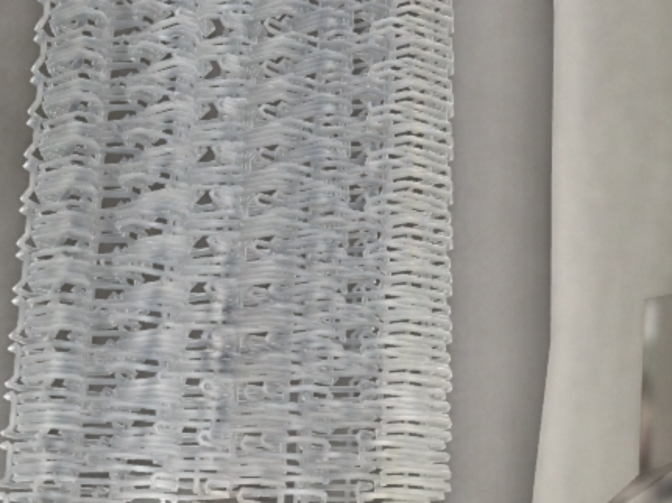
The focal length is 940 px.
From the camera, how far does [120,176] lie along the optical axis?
0.550 ft

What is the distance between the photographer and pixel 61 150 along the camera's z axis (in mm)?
180

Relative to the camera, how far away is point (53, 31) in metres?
0.184

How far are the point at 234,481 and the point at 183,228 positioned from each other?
4.7cm

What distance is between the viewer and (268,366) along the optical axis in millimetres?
154

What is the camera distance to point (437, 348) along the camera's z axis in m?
0.165

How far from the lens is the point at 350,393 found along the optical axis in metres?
0.163

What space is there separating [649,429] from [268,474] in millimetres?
84

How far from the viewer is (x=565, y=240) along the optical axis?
0.154m

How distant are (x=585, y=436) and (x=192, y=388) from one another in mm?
72

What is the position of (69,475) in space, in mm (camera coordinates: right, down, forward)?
(-44, 37, 150)

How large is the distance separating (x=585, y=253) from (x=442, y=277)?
0.037m

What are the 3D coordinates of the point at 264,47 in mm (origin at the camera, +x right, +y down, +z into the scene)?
(-13, -36, 177)

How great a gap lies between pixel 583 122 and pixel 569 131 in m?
0.012

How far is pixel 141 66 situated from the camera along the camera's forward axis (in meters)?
0.178

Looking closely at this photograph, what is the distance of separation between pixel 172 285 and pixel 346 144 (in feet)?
0.134

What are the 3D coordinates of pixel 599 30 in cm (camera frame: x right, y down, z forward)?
(3.6, -2.9, 13.5)

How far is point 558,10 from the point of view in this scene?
0.178 m
